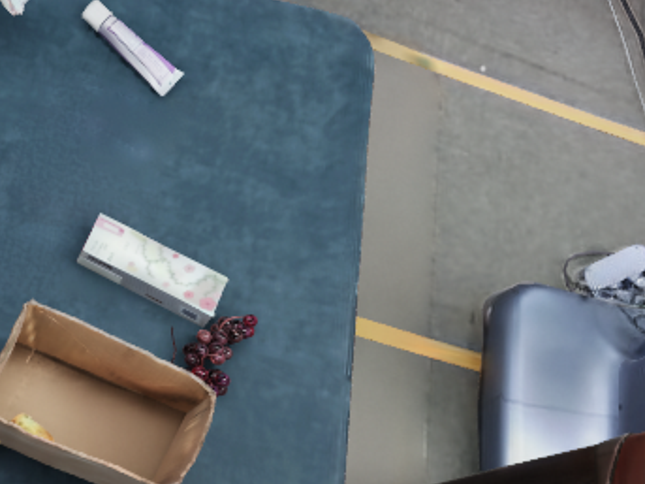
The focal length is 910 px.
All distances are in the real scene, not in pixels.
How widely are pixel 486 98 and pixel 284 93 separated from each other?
4.321 ft

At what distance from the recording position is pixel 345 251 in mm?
1351

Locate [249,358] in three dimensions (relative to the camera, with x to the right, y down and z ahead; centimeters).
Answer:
(-9.9, 15.7, 122.4)

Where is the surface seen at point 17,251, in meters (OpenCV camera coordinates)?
(-0.393, 0.011, 1.144)

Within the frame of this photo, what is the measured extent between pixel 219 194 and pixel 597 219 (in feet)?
5.202

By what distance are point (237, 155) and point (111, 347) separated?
41.9cm

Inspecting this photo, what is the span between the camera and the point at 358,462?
2.056m

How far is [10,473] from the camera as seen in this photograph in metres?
1.038

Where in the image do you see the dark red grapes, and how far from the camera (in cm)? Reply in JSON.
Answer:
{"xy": [230, 328], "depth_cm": 121.3}

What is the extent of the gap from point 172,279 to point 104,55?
14.34 inches

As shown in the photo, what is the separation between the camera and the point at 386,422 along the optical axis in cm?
212.3

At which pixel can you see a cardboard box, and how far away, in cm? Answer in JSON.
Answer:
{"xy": [140, 417], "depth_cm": 112.6}

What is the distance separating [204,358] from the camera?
1.197 metres

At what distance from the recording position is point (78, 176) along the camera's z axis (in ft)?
3.999

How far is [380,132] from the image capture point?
7.973 feet

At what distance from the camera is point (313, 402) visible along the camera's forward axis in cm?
124.0
